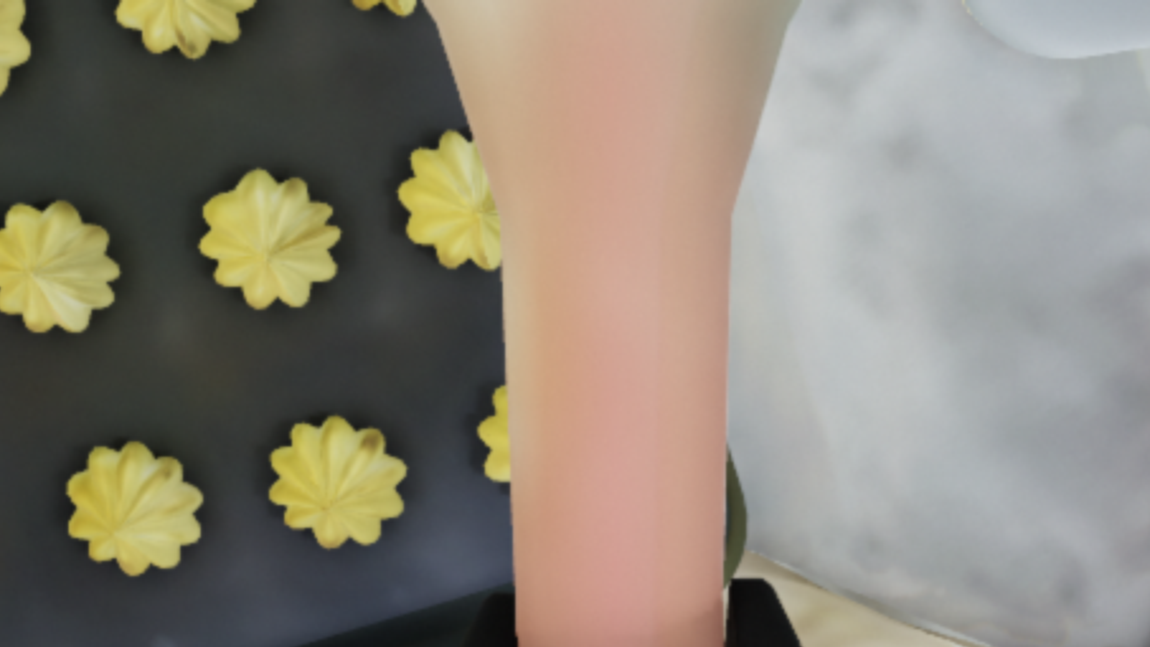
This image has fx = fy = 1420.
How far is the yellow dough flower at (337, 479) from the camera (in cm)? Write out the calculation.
True size ≈ 3.3 cm
Endpoints: (333, 547), (341, 418)
Apparent size = √((341 − 333)² + (547 − 418)²) = 129 px
Depth = focal length × true size / apparent size = 1420 × 3.3 / 129 = 36.3 cm
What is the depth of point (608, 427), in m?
0.105
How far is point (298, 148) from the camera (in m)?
0.355
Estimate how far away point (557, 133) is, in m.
0.101
